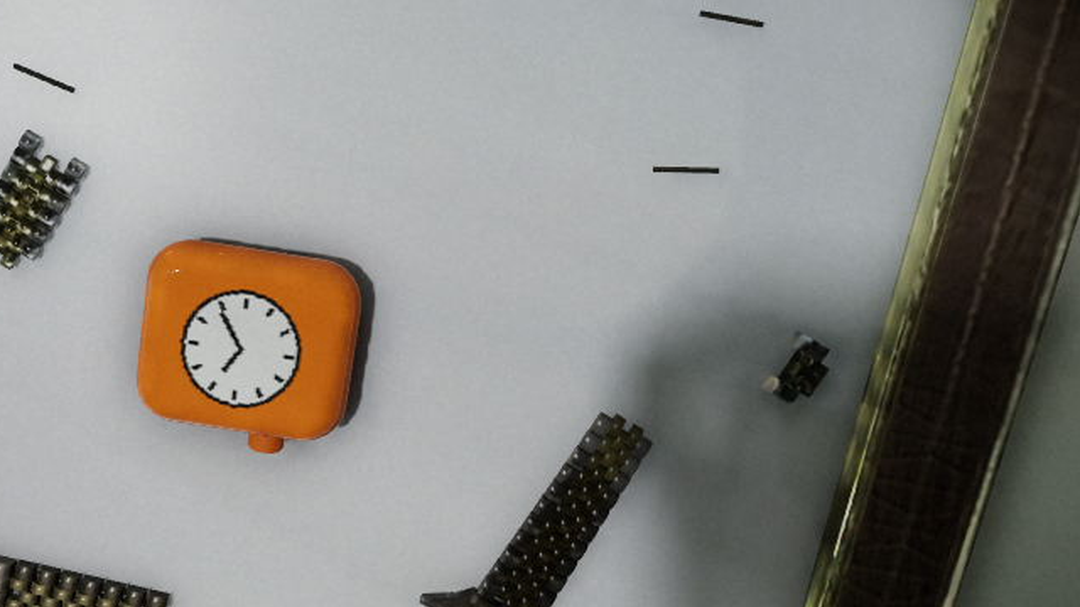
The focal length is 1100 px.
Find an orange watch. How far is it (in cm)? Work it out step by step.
Location: (203, 333)
Opposite edges: (140, 332), (352, 365)
Apparent size = sqrt((352 - 140)^2 + (365 - 332)^2) = 215 px
Real size ≈ 4.0 cm
Depth = focal length * real size / apparent size = 1100 * 4.0 / 215 = 20.5 cm
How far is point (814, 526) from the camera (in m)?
0.23
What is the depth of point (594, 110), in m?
0.21
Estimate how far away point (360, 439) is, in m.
0.22
